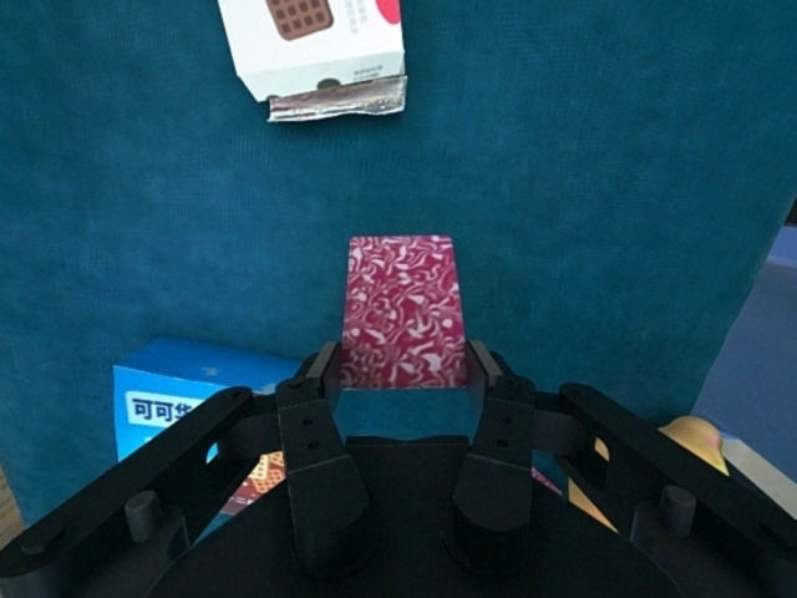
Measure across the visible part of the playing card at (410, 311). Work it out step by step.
True size ≈ 5.7 cm
Endpoints: (345, 313), (460, 311)
Size in the image = √((460 − 345)² + (313 − 311)²) = 115 px
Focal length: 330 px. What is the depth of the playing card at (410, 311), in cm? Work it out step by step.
Depth = focal length × true size / size in the image = 330 × 5.7 / 115 = 16.4 cm
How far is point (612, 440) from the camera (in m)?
0.082
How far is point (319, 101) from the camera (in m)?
0.233
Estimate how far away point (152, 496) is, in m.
0.065
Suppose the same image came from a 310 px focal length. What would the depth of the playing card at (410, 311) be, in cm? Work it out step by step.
Depth = focal length × true size / size in the image = 310 × 5.7 / 115 = 15.4 cm
